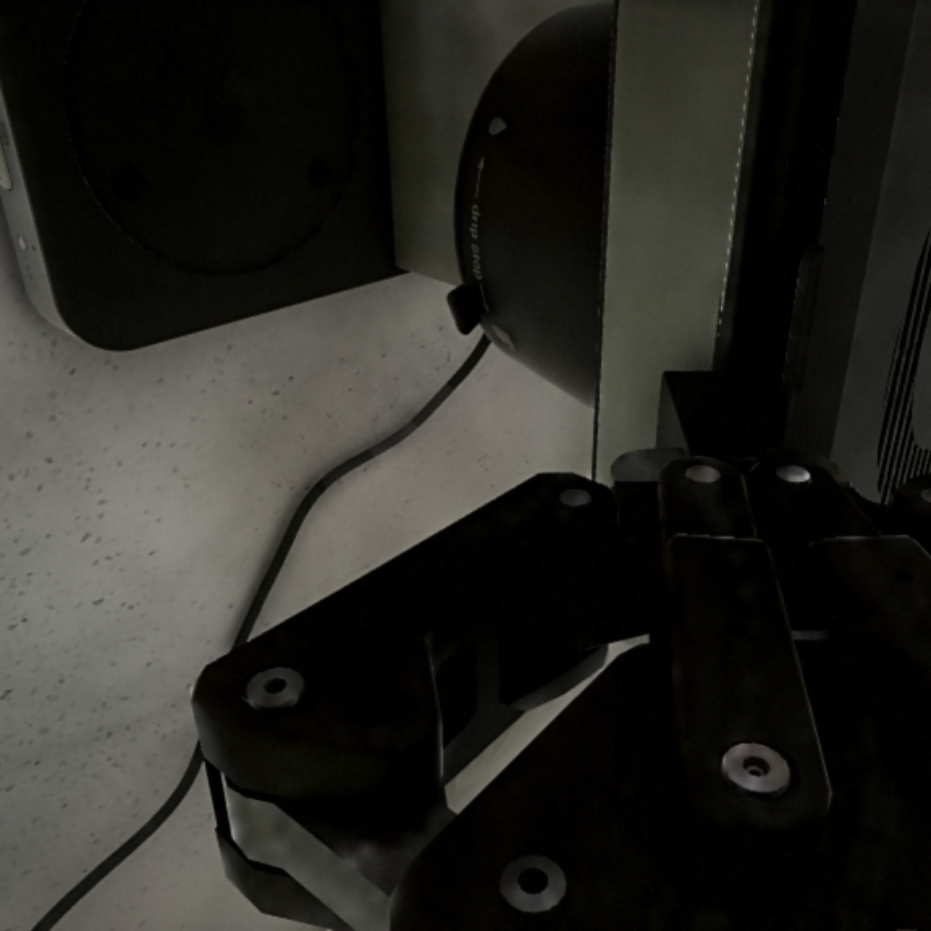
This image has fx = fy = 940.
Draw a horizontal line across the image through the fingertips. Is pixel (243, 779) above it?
nope
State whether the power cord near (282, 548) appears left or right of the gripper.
left
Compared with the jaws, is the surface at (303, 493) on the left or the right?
left
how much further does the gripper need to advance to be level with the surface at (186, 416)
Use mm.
276 mm
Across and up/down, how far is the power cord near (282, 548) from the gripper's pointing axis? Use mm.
left: 169 mm; down: 224 mm
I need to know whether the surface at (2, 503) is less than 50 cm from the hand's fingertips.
yep
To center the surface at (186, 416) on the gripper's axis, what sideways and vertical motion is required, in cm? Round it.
left: 20 cm; down: 13 cm
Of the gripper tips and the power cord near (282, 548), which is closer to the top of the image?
the gripper tips
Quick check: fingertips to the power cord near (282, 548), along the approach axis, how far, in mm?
300 mm
